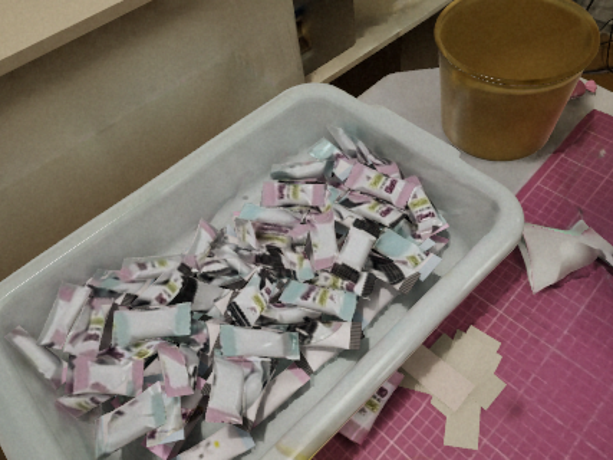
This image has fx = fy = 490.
Q1. How far is the surface at x=78, y=328 from where the picture was taken?
A1. roughly 0.418 m

Q2. In this picture, how far from the camera is the golden bucket at x=539, y=65?
A2. roughly 0.563 m

Q3. Along the viewing direction, how far away is the surface at x=62, y=275?
A3. roughly 0.455 m

Q4. Length of the straight line joining the beige paper slip at x=424, y=361 and the golden bucket at x=539, y=65?
A4. roughly 0.377 m

Q5. I need to know which of the beige paper slip at x=424, y=361 and the surface at x=408, y=178 is farther from the camera.
A5. the surface at x=408, y=178

